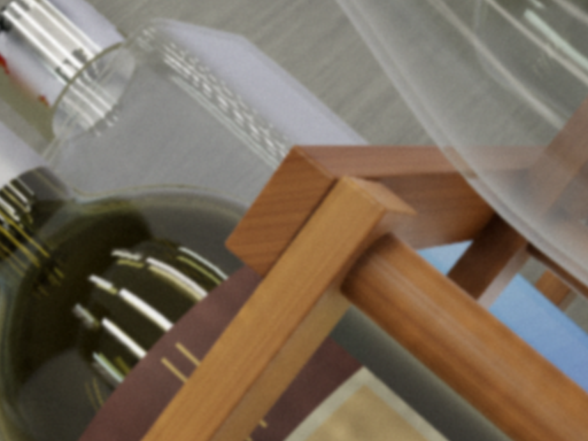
How far back from the lens is the spot at (503, 425) (cm)? Answer in JSON.
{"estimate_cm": 21.9}
Kindly provide the distance between the spot at (360, 177) and the spot at (496, 418). I need it in cm. Answer in JSON.
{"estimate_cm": 4.1}
camera to the spot at (337, 252) distance pls
I need it in cm. Answer in JSON.
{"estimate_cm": 22.2}
Is the spot at (48, 52) less than 30 centimeters out from the lens? Answer in JSON.
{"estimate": false}
If I drew a straight line from the spot at (48, 52) to the spot at (252, 232), how long would it be (cm)? Answer in JSON.
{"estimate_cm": 20.2}
What is the range offset of the spot at (459, 209) behind the spot at (360, 177) (cm)? Answer in JSON.
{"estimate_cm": 6.4}
Along the viewing direction, how far away is the spot at (252, 232) (cm)? Answer in JSON.
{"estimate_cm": 22.7}
Compute the norm of the vector from the spot at (459, 209) to the spot at (337, 252). I need it in cm. Answer in JSON.
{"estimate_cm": 7.8}
